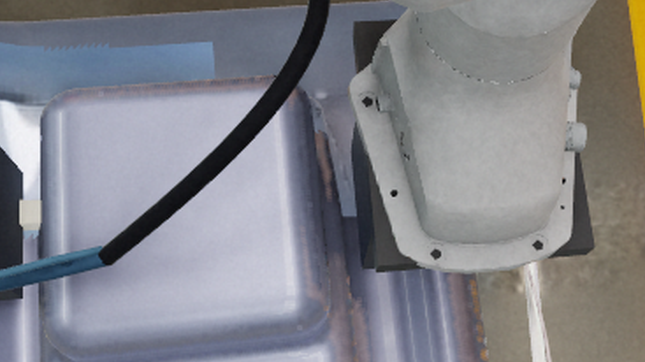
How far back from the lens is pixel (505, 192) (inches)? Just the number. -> 27.7
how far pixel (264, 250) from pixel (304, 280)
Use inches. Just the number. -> 1.5
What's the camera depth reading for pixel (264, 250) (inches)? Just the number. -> 29.4
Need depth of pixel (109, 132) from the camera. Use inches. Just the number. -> 30.4
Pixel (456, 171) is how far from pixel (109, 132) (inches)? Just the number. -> 10.4
